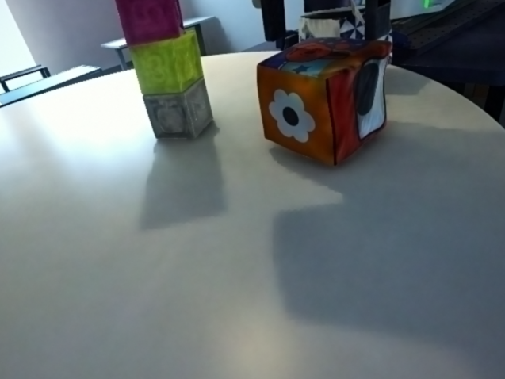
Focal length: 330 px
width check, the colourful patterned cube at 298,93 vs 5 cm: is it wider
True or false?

true

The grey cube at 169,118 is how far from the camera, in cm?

37.2 cm

